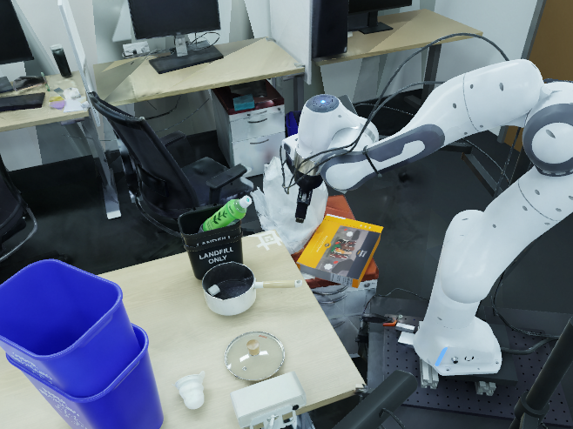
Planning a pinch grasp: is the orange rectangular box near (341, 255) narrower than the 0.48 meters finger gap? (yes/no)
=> yes
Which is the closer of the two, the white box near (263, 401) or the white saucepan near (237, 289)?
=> The closer one is the white box.
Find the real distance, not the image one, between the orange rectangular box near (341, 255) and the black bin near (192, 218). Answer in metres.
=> approx 0.63 meters
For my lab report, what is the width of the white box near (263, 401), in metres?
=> Approximately 0.18 meters.
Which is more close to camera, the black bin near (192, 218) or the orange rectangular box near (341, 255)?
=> The black bin is nearer the lens.
